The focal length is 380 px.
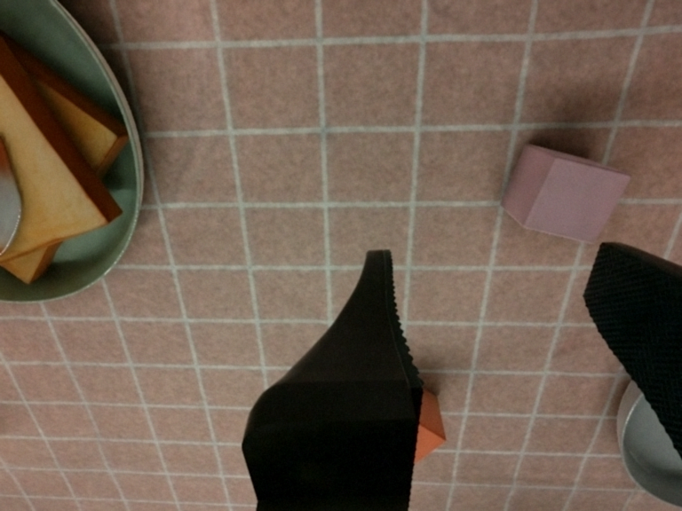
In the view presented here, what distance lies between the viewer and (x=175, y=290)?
0.776 ft

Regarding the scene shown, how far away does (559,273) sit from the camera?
0.218 m

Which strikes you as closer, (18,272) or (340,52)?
(340,52)

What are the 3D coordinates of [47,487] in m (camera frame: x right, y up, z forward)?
(-0.258, -0.204, 0.333)

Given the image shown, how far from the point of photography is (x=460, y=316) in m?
0.234

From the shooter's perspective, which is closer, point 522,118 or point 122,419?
point 522,118

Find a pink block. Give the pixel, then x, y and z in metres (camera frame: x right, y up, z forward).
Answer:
[571,208], at (0.101, 0.021, 0.167)

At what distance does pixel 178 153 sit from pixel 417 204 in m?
0.129

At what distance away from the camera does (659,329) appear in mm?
93

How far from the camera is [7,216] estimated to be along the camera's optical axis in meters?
0.175

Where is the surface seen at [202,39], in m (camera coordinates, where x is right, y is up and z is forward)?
(-0.064, 0.100, 0.176)

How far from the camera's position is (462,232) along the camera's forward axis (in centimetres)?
21.0

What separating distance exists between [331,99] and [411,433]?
16.8cm

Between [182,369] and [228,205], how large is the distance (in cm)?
13.0

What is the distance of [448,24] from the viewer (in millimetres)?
168

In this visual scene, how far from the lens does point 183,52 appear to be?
0.178 m

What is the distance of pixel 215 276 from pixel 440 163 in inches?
5.70

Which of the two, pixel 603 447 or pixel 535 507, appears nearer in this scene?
pixel 603 447
